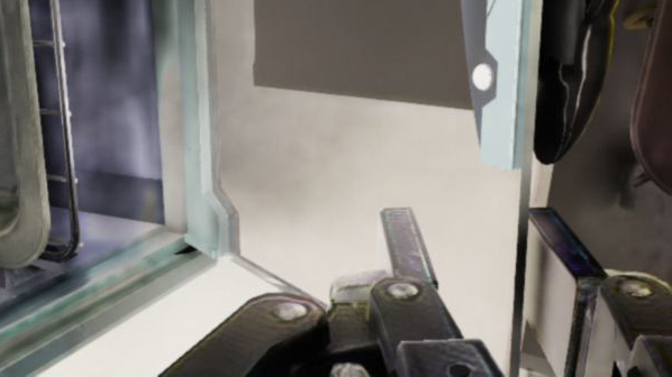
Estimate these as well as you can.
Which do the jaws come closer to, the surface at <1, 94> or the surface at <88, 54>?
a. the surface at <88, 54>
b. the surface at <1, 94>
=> b.
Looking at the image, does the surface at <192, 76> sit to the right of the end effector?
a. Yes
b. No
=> b.
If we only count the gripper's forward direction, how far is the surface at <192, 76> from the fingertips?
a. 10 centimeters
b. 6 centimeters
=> a.
